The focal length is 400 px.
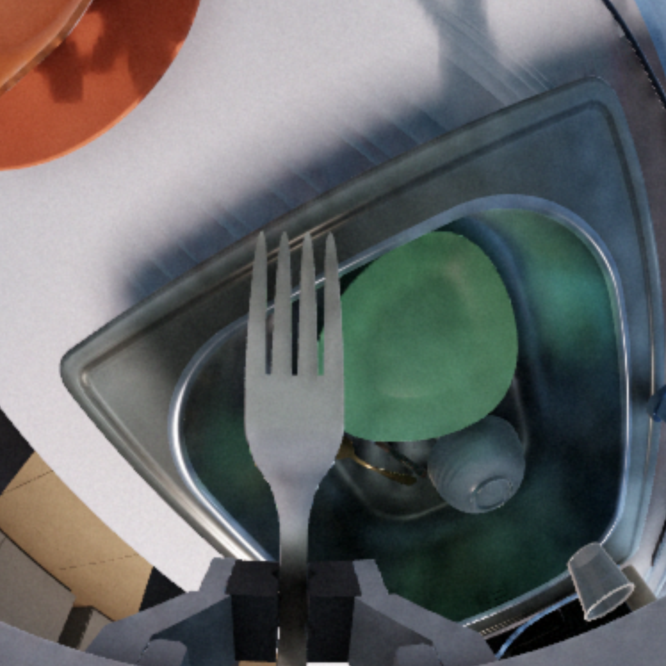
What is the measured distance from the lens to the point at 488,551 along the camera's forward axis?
0.467 meters

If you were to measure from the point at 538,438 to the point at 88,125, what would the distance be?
1.925ft

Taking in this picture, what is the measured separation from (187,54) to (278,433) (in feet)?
0.628

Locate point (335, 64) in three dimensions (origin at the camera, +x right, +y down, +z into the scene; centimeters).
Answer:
(0.5, -13.5, 16.9)

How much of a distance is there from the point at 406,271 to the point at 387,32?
237mm

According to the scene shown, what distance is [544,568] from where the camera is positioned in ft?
1.324

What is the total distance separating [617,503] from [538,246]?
0.975 feet

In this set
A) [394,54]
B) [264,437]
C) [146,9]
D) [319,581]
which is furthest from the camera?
[394,54]

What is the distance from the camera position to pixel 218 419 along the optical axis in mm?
326

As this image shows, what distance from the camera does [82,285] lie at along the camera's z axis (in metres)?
0.200

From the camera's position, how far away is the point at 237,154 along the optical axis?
183 mm

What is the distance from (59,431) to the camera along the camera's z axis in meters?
0.238

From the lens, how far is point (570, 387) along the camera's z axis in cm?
36.5

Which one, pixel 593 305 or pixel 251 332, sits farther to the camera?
pixel 593 305

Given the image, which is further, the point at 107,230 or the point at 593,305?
the point at 593,305

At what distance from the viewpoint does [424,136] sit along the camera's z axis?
0.186 metres

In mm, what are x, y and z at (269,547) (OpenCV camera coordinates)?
(-52, 192, 315)
